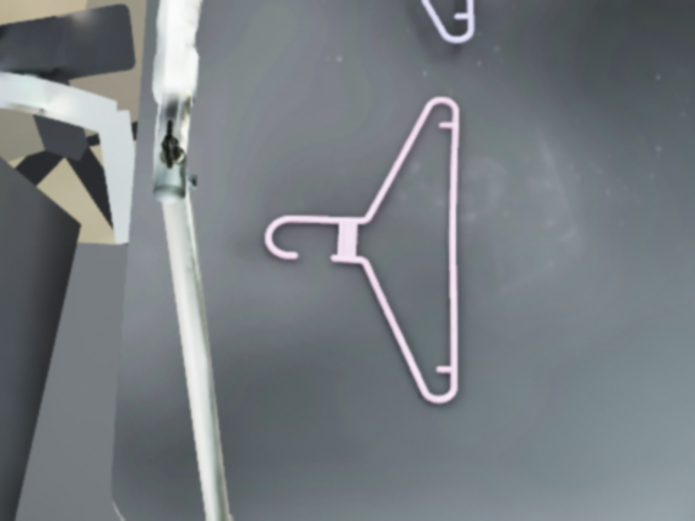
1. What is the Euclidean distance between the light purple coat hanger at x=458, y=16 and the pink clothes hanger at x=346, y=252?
32cm
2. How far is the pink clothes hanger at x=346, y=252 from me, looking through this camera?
215cm
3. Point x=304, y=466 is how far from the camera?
202cm
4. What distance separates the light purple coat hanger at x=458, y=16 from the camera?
228cm
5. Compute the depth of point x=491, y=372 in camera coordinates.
208cm
